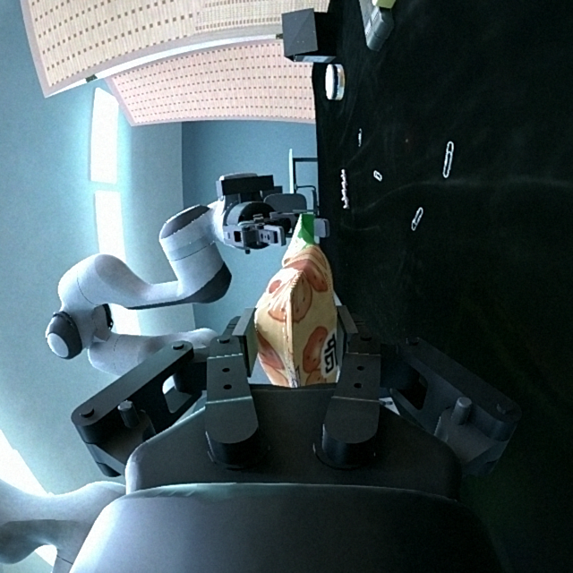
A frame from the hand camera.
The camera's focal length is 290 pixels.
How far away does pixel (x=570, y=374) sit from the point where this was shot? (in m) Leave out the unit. 0.075
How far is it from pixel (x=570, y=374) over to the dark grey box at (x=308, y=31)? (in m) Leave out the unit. 0.609
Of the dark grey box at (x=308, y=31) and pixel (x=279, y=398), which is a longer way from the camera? dark grey box at (x=308, y=31)
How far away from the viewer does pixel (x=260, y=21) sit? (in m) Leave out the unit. 0.544
